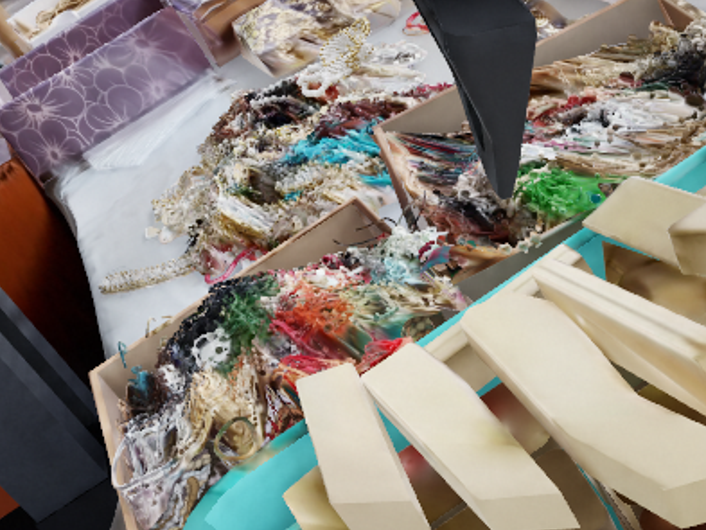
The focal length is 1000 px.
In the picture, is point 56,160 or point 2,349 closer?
point 2,349

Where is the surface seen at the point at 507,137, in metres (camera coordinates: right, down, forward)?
(0.039, -0.032, 0.253)

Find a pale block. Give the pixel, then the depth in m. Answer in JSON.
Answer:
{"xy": [661, 362], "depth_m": 0.372}

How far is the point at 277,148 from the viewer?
867 mm

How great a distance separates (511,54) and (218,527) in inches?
12.08

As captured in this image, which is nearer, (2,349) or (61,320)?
(2,349)

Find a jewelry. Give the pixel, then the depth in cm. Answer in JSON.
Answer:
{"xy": [239, 311], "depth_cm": 56.4}

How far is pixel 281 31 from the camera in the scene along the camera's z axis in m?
1.072

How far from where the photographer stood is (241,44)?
1144 mm

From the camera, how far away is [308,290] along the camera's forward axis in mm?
558

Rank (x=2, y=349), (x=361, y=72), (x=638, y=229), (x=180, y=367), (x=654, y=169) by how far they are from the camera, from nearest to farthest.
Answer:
(x=638, y=229), (x=654, y=169), (x=180, y=367), (x=2, y=349), (x=361, y=72)

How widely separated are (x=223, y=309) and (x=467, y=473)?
0.242 m

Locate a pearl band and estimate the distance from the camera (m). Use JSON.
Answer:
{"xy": [180, 266], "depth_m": 0.845}

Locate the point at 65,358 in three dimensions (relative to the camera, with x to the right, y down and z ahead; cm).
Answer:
(-36.7, 11.9, 127.1)

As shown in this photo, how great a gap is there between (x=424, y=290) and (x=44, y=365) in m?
0.518

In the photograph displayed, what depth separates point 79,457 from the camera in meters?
0.879

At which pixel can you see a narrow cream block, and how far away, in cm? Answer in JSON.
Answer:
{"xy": [455, 439], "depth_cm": 38.8}

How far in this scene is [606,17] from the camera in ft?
2.329

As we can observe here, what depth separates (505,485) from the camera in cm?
35.8

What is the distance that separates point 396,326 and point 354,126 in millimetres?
338

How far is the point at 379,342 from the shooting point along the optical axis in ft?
1.591
